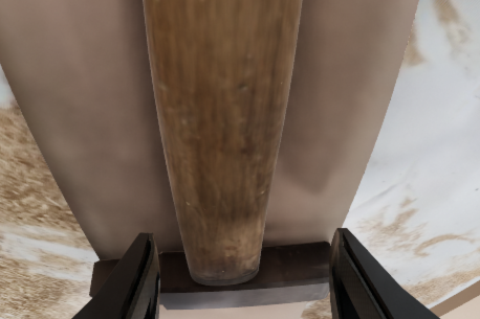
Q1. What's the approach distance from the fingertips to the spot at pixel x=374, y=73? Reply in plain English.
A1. About 1.2 cm.

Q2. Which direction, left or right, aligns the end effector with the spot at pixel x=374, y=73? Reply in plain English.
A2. From what I can see, right.

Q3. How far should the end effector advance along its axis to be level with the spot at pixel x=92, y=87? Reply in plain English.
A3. 1.1 cm.

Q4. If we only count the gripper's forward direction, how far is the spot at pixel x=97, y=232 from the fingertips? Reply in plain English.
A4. 2.2 cm from the fingertips.

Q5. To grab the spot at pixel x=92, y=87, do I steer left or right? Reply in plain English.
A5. I'm going with left.

